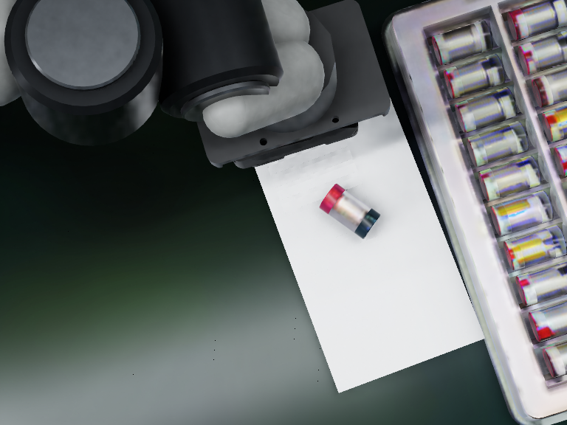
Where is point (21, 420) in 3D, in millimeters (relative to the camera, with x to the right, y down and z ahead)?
(-163, 129, 751)

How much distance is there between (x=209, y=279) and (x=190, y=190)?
0.058 meters

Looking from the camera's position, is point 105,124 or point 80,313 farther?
point 80,313

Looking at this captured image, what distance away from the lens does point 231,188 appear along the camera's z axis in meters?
0.761

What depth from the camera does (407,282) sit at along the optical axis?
2.438ft

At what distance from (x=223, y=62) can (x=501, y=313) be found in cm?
28.0

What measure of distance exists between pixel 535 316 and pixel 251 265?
17.6 cm

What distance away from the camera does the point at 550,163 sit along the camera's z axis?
72.5 cm

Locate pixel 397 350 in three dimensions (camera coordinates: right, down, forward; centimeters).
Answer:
(7.0, 8.5, 73.8)

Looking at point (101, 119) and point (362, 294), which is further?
point (362, 294)

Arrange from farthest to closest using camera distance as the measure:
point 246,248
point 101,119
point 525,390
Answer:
1. point 246,248
2. point 525,390
3. point 101,119

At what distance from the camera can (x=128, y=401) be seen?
74.8cm

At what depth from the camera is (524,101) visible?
28.85 inches

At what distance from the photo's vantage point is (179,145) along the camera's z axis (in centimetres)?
76.8

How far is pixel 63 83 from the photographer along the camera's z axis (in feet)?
1.578

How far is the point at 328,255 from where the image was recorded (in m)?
0.749

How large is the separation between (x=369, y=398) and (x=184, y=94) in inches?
11.28

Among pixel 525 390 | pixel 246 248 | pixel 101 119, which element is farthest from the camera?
pixel 246 248

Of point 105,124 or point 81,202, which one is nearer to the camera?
point 105,124

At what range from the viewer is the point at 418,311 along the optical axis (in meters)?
0.740

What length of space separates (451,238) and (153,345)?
0.197 m

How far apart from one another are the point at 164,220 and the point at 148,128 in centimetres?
6.1

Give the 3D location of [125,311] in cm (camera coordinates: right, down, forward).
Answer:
(-9.9, 6.2, 75.6)
